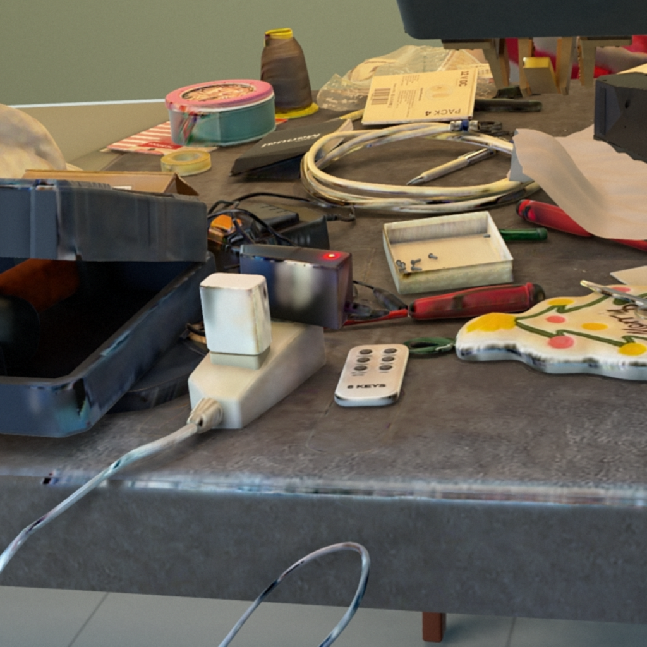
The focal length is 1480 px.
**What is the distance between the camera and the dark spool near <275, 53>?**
153.8 cm

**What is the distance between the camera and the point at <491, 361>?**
90.2 cm

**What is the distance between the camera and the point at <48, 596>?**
214.4 cm

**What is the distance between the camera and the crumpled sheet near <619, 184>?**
115.1 cm

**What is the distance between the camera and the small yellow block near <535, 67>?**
94.4 cm

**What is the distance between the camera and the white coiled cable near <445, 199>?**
118.7 cm

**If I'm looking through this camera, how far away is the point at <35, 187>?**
80.9 cm

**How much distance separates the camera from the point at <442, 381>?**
88.1 cm

